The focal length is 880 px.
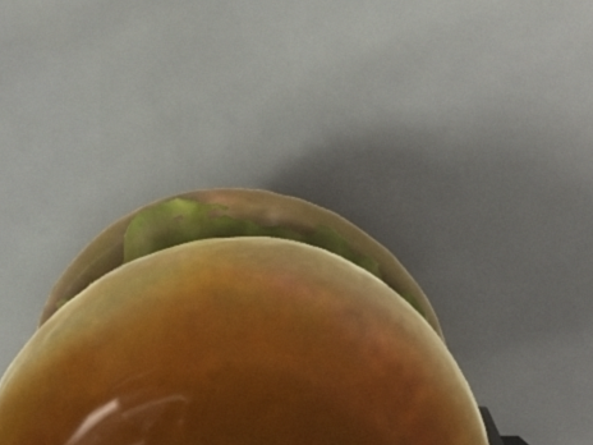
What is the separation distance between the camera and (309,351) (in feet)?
0.398

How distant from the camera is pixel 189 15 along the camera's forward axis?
0.201 m

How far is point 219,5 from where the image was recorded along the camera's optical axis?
0.200m

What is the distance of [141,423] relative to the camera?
12.0 centimetres

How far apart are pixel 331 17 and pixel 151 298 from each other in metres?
0.101

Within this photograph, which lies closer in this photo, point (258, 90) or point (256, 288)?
point (256, 288)

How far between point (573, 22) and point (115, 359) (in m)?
0.138

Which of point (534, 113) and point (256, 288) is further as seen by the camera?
point (534, 113)

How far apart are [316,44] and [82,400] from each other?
0.364 feet

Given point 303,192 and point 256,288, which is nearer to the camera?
point 256,288

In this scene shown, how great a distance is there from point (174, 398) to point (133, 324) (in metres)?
0.012

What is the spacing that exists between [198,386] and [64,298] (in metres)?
0.050

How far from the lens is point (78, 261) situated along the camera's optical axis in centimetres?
16.0

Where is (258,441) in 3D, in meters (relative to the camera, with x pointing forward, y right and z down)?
(0.121, -0.005, 0.030)

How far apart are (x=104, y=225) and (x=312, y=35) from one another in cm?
6.9

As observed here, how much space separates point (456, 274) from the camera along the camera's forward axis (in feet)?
0.741

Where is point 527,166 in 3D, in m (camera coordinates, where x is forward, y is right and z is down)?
(0.217, 0.056, -0.014)

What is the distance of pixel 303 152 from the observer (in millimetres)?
213

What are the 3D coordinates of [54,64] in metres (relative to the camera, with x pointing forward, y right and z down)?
(0.203, -0.057, -0.037)

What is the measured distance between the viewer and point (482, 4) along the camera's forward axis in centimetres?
20.2

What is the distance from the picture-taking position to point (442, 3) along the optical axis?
0.663 ft
